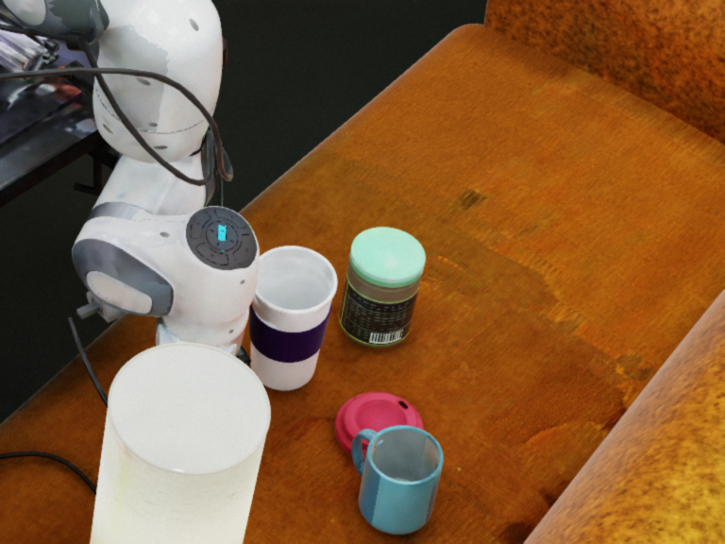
The estimated distance from the container at pixel (363, 307) to the blue mug at pixel (394, 481) is one foot.
The container at pixel (363, 307) appears at a camera distance of nine feet.
Seen from the camera, point (177, 186) lies at a depth of eight feet.
From the lens, the blue mug at pixel (394, 481) is about eight feet away.
From the viewpoint of this photo, point (692, 467) is seven feet away.
Going straight from point (149, 291) to the lamp power cord at pixel (14, 454) covers one foot.
